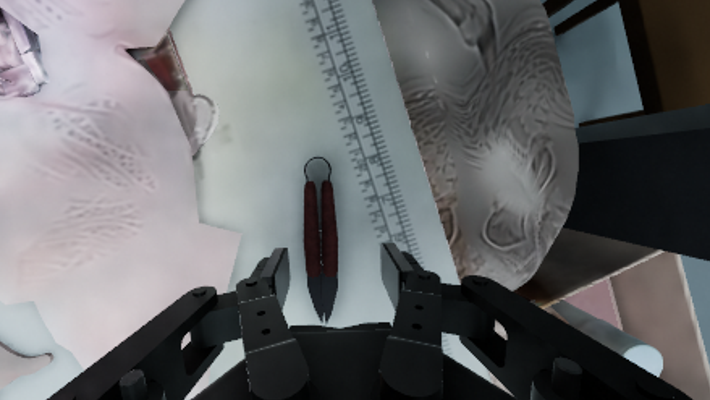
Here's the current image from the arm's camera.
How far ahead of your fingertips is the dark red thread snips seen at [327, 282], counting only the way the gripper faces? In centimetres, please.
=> about 1.7 centimetres
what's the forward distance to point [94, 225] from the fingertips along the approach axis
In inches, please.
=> about 0.6 inches
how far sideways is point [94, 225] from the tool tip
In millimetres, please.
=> left 142 millimetres
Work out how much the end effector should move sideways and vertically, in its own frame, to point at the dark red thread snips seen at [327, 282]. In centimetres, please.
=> left 0.4 centimetres, down 1.9 centimetres
